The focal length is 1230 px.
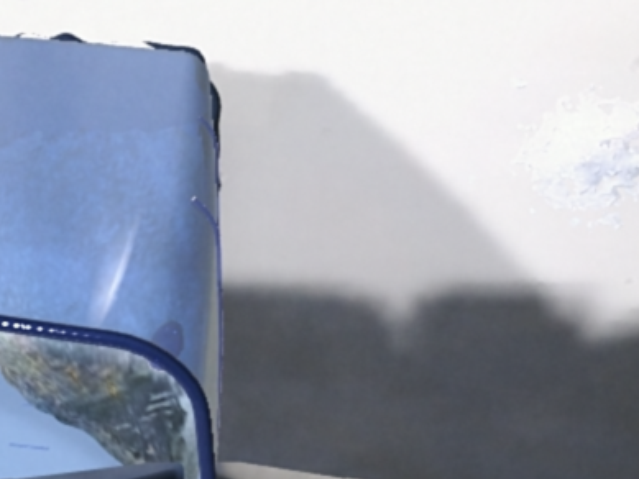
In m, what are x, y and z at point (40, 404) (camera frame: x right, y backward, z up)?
(-0.039, -0.168, -0.023)

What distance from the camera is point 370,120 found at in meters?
0.194

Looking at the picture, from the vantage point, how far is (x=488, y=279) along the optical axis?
0.682ft

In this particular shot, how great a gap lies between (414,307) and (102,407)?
0.231ft

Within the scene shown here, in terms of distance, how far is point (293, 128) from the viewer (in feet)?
0.643

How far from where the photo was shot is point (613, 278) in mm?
205

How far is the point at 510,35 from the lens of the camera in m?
0.183

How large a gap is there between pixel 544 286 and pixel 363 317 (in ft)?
0.103

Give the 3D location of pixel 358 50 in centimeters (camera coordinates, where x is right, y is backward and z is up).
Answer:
(0.6, -18.7, 2.9)

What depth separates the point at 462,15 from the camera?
0.598ft

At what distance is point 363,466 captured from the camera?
0.771ft

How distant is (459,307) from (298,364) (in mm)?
32

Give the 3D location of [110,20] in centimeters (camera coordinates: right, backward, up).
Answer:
(-3.3, -18.9, 3.4)

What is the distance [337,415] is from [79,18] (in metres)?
0.088

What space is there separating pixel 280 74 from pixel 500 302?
0.055m

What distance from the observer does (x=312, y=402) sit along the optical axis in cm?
22.8

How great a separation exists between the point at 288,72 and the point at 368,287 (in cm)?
4.2

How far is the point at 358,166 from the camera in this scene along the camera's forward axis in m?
0.199
